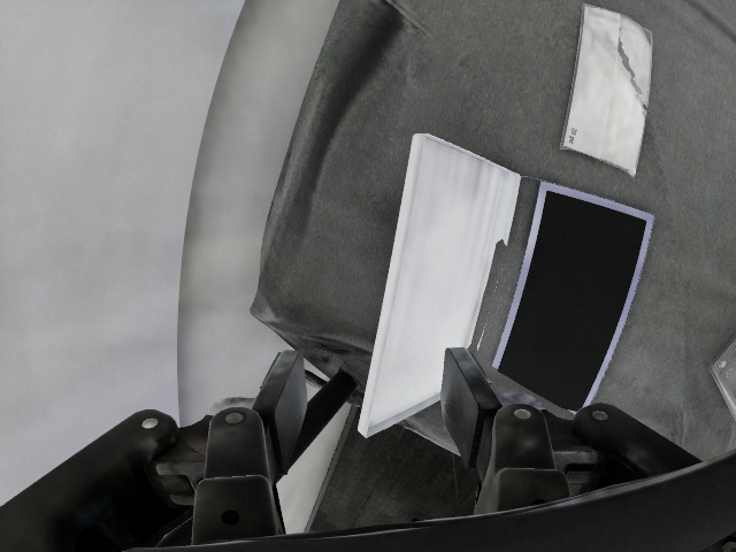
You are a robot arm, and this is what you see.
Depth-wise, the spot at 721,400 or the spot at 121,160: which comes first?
The spot at 121,160 is closer.
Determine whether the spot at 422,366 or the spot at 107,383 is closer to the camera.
Pretty sure it's the spot at 107,383.
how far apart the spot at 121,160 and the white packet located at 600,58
Around 338 mm.
